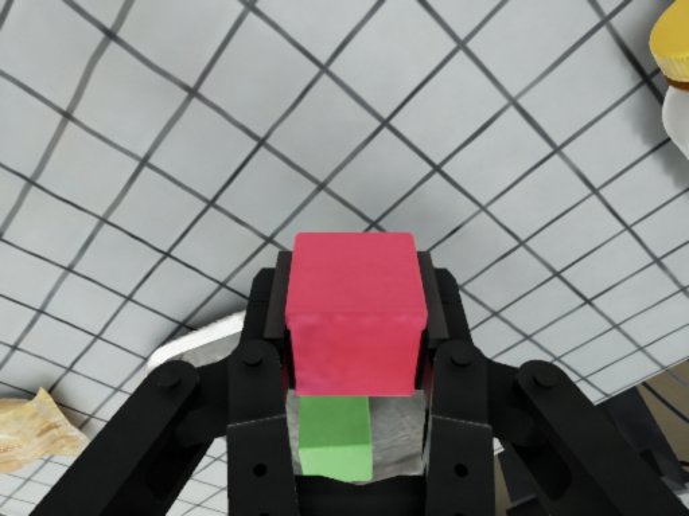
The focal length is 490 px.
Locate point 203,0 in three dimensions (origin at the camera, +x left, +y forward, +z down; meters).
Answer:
(0.057, 0.198, -0.105)

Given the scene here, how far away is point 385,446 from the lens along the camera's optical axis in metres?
0.429

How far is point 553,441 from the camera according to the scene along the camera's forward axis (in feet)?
0.339

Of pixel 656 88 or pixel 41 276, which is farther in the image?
pixel 41 276

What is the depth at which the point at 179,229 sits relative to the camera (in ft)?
0.894

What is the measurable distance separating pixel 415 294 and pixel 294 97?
0.450 ft

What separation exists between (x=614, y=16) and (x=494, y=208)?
10.3 cm

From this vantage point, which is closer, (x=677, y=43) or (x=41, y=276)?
(x=677, y=43)

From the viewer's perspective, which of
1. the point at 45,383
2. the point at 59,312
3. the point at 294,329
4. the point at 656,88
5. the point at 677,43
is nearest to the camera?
the point at 294,329

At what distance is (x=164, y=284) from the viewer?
300 millimetres

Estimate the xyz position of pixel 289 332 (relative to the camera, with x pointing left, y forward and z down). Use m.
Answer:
(0.014, 0.124, 0.019)

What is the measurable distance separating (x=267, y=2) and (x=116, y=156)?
0.107 m

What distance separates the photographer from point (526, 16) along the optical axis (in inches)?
8.12

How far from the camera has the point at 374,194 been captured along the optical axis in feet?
0.859

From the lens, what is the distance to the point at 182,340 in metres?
0.308

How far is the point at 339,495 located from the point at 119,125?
0.674ft

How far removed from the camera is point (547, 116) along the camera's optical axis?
0.236 m

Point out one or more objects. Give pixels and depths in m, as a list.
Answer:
- small pink cube (354, 331): 0.124 m
